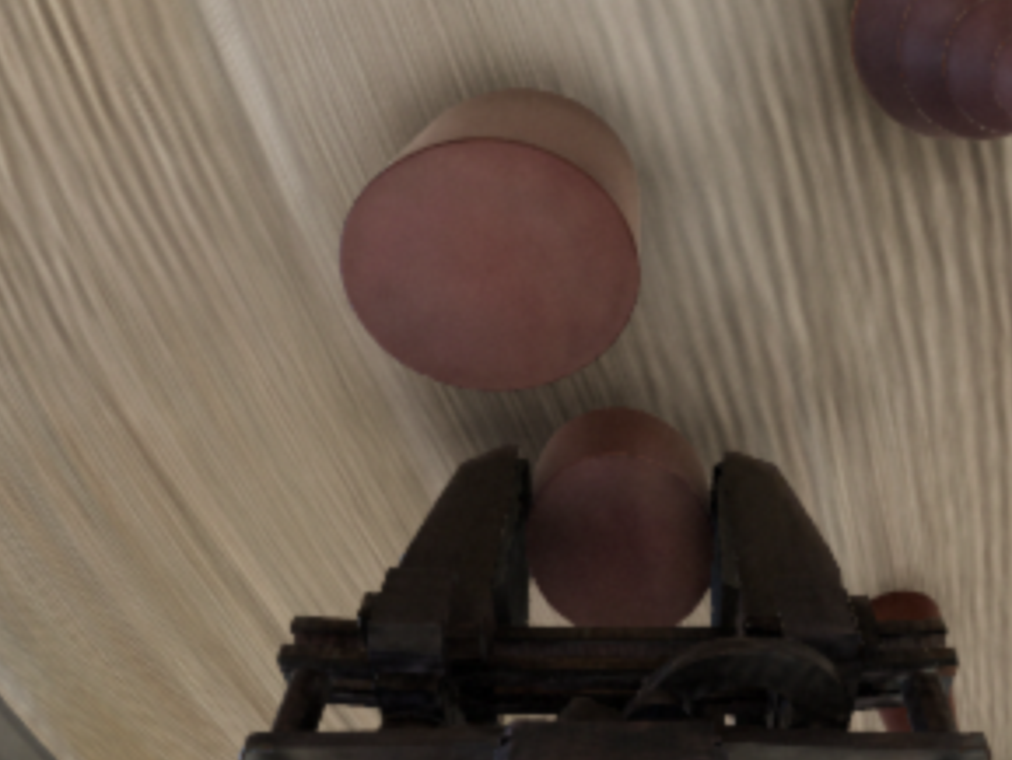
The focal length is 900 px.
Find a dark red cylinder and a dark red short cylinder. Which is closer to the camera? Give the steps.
Dark red cylinder: pixel (453, 232), depth ~ 11.5 cm
Dark red short cylinder: pixel (649, 569), depth ~ 15.6 cm
Comparison: 11.5 < 15.6
Closer: dark red cylinder
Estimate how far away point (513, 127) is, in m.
0.116
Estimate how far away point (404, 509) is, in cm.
18.5
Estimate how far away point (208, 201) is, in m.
0.153
